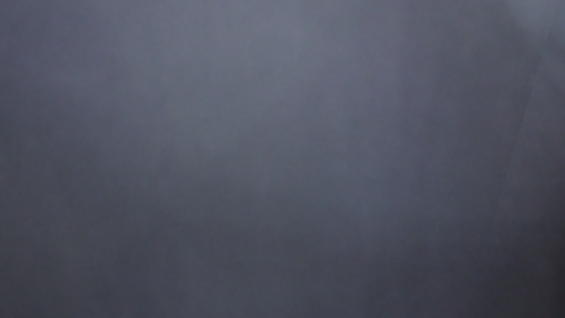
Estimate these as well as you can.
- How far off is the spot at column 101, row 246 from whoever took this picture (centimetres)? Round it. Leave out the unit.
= 11
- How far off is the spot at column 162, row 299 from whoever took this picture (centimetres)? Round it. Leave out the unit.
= 12
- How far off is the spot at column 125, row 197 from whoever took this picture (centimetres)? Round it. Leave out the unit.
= 11
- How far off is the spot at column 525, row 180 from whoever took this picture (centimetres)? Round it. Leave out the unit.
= 10
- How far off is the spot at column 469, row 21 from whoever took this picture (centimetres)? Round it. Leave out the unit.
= 10
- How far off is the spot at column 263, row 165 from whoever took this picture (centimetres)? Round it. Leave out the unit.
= 11
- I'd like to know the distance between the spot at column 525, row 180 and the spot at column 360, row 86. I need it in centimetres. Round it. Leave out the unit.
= 2
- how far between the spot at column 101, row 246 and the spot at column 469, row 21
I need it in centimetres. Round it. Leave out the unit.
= 5
